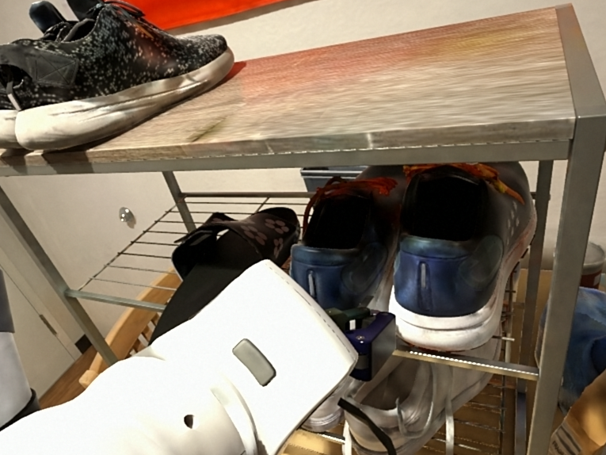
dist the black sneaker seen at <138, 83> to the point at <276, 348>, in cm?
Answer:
35.7 cm
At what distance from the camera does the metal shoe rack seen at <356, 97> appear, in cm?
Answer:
33.8 cm
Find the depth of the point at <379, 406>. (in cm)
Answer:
52.3 cm
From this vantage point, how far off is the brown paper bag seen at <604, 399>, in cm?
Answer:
52.7 cm
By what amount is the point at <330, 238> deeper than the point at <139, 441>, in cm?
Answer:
38.2 cm
